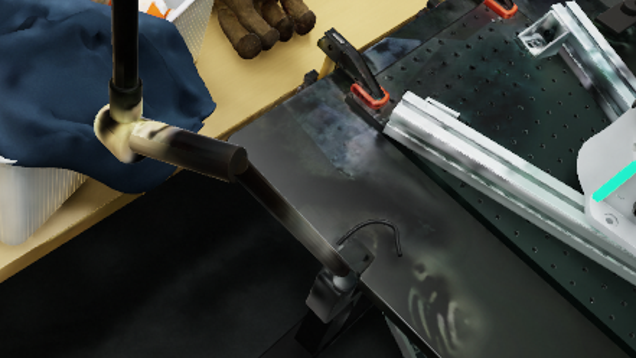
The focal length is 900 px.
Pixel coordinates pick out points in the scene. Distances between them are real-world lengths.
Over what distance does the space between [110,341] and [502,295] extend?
962mm

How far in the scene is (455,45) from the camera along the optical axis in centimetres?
112.1

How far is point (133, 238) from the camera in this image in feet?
5.975

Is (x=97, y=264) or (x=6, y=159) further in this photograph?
(x=97, y=264)

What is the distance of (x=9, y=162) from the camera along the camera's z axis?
2.568 ft

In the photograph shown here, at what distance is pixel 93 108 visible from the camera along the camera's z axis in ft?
2.727

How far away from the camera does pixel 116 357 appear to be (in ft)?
5.462

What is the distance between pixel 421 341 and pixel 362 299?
2.892 feet

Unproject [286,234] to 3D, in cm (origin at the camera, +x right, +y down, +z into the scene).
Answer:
(-6.8, 11.9, 192.2)

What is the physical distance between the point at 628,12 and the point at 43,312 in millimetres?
1141

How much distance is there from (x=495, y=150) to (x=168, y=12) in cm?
38.0

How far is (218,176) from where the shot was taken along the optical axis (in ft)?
2.298

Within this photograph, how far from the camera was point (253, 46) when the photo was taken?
1134 millimetres

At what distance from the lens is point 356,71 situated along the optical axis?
1.027 m

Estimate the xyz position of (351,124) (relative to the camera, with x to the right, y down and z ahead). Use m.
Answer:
(0.037, -0.061, 1.021)

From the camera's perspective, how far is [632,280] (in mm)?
966

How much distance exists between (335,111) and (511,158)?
0.201 meters

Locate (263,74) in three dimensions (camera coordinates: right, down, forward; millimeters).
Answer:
(-70, -133, 1145)

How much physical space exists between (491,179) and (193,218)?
102.2 cm
